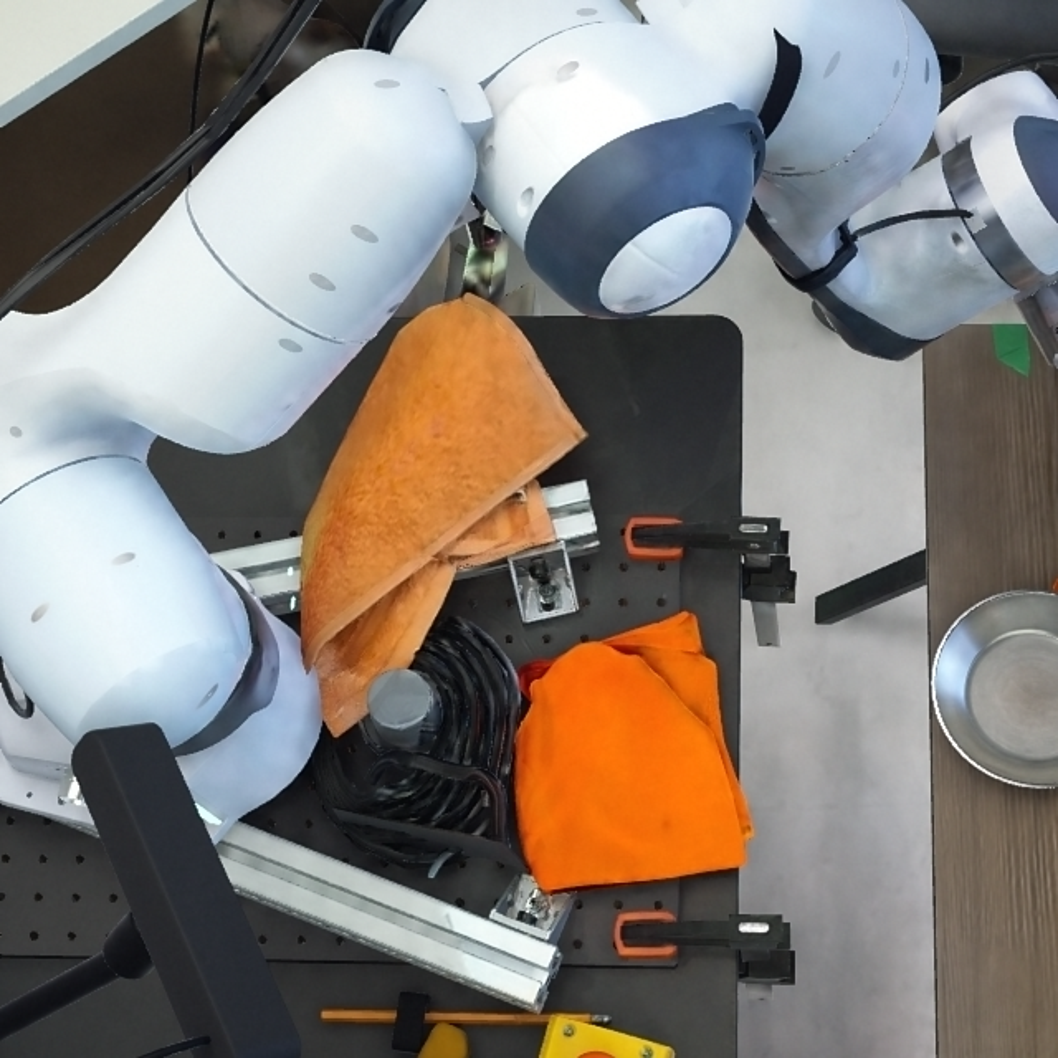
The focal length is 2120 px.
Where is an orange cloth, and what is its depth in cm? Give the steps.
Pixel: (662, 762)
Opposite edges: (592, 641), (647, 882)
Span in pixels = √((647 − 592)² + (882 − 641)²) = 247 px
Physical span ≈ 16.1 cm
Distance from the camera = focal length × physical span ÷ span in pixels = 2120 × 16.1 ÷ 247 = 138.2 cm
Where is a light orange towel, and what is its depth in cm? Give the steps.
Pixel: (402, 546)
Opposite edges: (301, 598), (546, 372)
Span in pixels = √((546 − 301)² + (598 − 372)²) = 333 px
Physical span ≈ 22.3 cm
Distance from the camera = focal length × physical span ÷ span in pixels = 2120 × 22.3 ÷ 333 = 142.0 cm
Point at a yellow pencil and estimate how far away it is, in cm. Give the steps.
Pixel: (478, 1015)
Opposite edges: (425, 1018), (611, 1018)
Span in pixels = 611 − 425 = 186 px
Physical span ≈ 11.7 cm
Distance from the camera = focal length × physical span ÷ span in pixels = 2120 × 11.7 ÷ 186 = 133.4 cm
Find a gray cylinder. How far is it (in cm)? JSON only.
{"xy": [410, 721], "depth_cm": 132.7}
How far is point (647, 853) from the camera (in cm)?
133.7
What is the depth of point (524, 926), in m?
1.306
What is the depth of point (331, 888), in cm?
133.9
